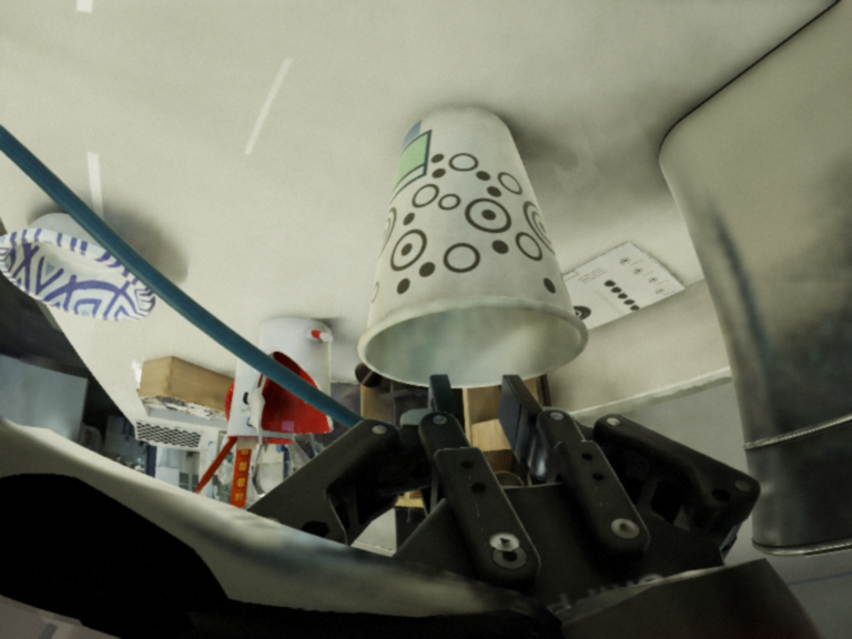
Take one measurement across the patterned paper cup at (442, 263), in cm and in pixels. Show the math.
Actual size ≈ 11.7 cm
Endpoints: (399, 153), (490, 385)
Size in pixels = √((490 - 399)² + (385 - 153)²) = 249 px
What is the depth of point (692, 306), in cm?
34.6
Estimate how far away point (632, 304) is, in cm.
37.8
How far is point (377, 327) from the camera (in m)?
0.128
